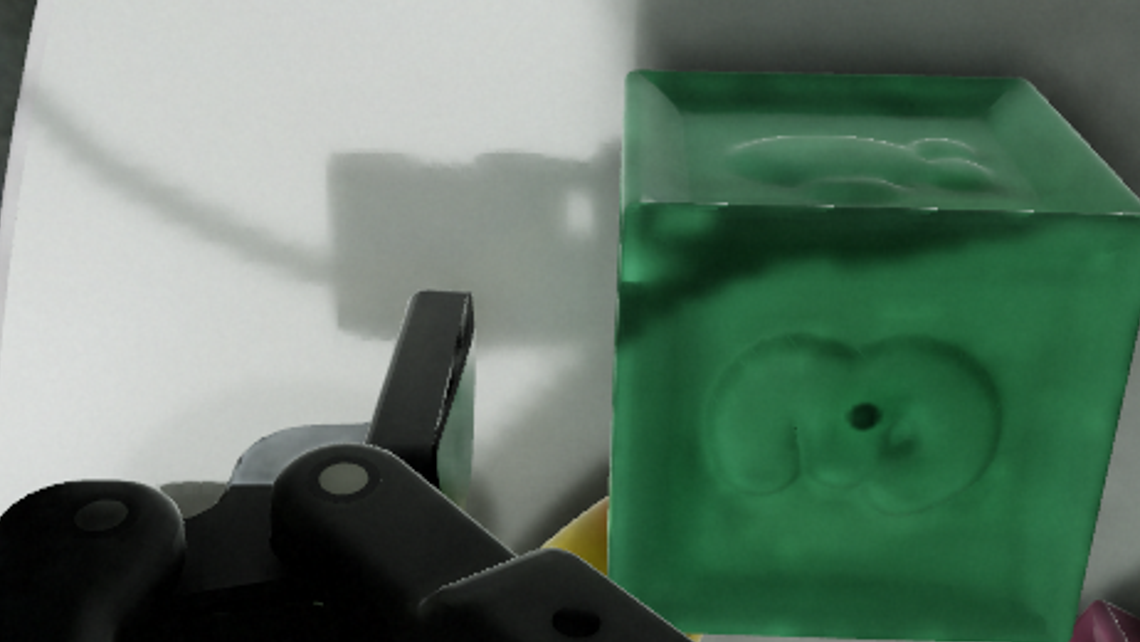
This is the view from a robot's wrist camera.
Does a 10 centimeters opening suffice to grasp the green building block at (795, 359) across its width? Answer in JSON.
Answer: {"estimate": true}
